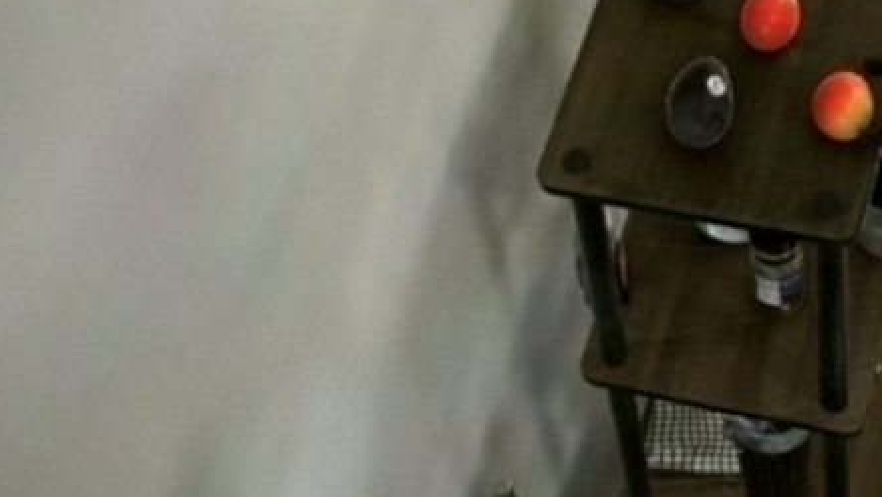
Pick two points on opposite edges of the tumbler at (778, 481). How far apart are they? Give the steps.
Physical size ~ 7.4 cm
Edges: (745, 487), (810, 476)
Size in the image = sqrt((810 - 745)**2 + (487 - 476)**2) = 66 px
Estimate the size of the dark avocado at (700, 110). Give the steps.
Physical size ~ 8.5 cm
Edges: (700, 58), (700, 149)
Size in the image = 149 - 58 = 91 px
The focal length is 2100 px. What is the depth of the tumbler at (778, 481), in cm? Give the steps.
Distance = focal length * physical size / size in the image = 2100 * 7.4 / 66 = 235.5 cm
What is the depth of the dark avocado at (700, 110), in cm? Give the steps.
Distance = focal length * physical size / size in the image = 2100 * 8.5 / 91 = 196.2 cm
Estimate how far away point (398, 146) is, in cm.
192.2
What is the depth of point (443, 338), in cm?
211.0
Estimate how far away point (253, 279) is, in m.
1.667
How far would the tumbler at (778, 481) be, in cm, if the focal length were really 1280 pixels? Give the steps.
Distance = focal length * physical size / size in the image = 1280 * 7.4 / 66 = 143.5 cm
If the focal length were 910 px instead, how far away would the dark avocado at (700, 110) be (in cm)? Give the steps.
Distance = focal length * physical size / size in the image = 910 * 8.5 / 91 = 85.0 cm
